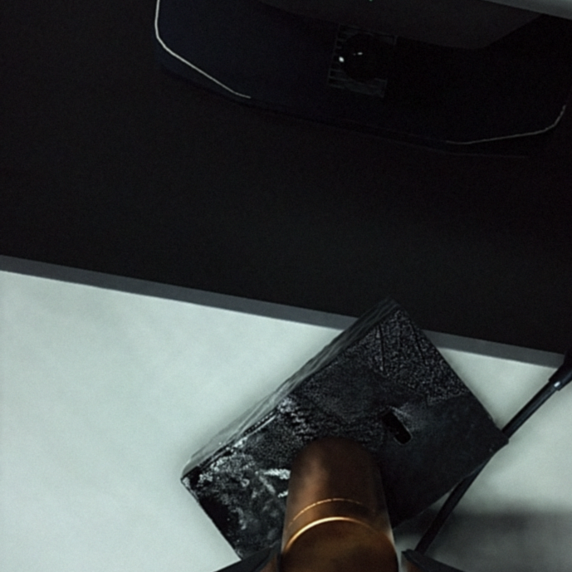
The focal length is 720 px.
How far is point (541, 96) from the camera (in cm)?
86.4
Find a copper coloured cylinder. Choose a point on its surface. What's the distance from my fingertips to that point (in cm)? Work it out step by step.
Where the fingertips would meet: pixel (338, 558), depth ~ 20.8 cm
Copper coloured cylinder: pixel (341, 456), depth ~ 24.0 cm
Forward = object depth - fingertip depth = 24.0 - 20.8 = 3.2 cm
Right of the fingertips ~ 0.2 cm
Down from the fingertips ~ -2.2 cm
Straight-line distance = sqrt(forward**2 + right**2 + down**2) = sqrt(3.2**2 + 0.2**2 + (-2.2)**2) = 3.9 cm
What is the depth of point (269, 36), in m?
0.862
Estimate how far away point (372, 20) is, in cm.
81.0
